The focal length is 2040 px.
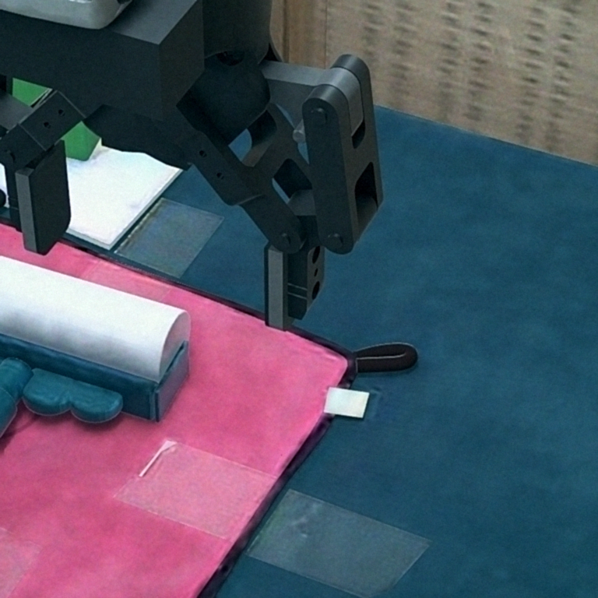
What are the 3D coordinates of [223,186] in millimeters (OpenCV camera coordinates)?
(-23, -35, 636)

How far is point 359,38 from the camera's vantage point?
1.533 meters

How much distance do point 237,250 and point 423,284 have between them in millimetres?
119

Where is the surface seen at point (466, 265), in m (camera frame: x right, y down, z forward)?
(0.105, -0.021, 1.276)

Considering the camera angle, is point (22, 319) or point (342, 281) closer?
point (22, 319)

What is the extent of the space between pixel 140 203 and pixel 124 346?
6.48 inches

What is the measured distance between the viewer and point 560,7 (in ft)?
4.807

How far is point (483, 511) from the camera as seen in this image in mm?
1134

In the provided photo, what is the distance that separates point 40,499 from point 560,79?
0.573 m

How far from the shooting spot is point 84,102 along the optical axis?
0.635 m

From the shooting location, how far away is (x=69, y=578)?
109.1cm

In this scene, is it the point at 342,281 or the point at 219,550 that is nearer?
the point at 219,550

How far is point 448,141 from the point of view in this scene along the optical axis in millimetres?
1362

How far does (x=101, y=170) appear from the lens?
1326mm

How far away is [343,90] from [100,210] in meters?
0.704

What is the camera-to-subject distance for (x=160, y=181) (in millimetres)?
1320

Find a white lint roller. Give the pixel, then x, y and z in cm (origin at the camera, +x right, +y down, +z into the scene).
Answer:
(100, 350), at (-11.4, 2.9, 117.1)

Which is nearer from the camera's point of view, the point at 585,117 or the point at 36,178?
the point at 36,178
